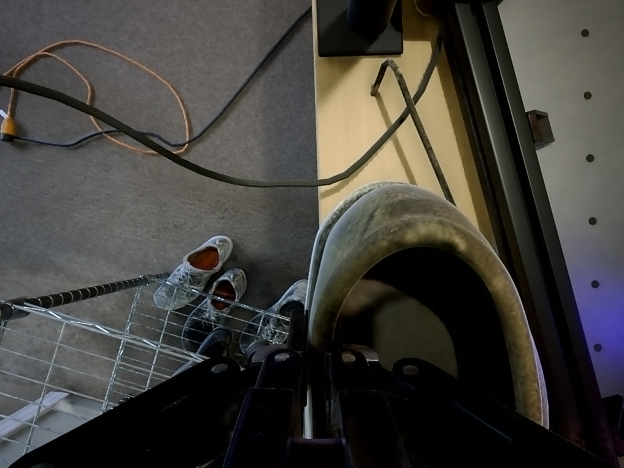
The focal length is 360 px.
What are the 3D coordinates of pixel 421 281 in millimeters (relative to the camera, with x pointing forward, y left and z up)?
(168, -51, -22)

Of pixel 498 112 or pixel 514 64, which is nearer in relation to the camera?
pixel 498 112

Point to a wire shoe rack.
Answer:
(14,305)

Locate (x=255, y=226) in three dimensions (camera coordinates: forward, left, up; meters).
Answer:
(1.100, 0.174, 0.021)

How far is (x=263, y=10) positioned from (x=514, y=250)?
46.28 inches

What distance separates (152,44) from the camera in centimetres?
111.3

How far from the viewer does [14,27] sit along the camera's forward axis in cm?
111.4

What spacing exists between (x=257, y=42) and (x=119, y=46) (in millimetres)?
427

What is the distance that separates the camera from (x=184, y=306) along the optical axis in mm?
1095

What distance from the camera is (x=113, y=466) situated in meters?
0.073

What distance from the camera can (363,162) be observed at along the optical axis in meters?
0.213

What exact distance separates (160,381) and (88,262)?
1.381ft

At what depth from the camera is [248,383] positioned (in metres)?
0.111

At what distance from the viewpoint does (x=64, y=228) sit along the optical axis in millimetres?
1100

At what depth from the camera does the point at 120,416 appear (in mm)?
88

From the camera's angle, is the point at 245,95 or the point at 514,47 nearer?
the point at 514,47

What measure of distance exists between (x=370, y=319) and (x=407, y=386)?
6.6 centimetres

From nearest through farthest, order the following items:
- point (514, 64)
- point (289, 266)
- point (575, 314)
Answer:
point (575, 314) < point (514, 64) < point (289, 266)
